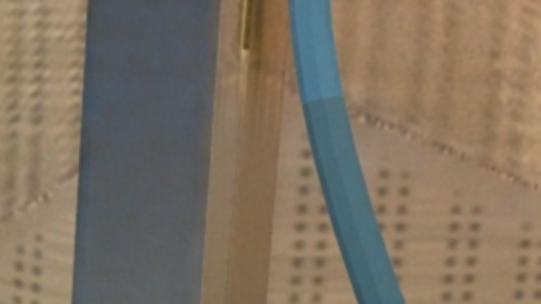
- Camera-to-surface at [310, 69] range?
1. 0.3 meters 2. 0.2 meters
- 1. 0.3 meters
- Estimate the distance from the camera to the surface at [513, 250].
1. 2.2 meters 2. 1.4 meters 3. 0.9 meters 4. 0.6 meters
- 2. 1.4 meters
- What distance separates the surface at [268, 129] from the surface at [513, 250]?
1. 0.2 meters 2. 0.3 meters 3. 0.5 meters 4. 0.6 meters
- 1. 0.2 meters
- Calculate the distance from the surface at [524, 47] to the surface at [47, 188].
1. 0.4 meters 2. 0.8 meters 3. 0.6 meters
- 1. 0.4 meters
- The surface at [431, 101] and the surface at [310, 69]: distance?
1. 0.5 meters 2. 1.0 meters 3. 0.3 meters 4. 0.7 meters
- 2. 1.0 meters
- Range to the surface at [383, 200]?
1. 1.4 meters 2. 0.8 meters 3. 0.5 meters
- 1. 1.4 meters
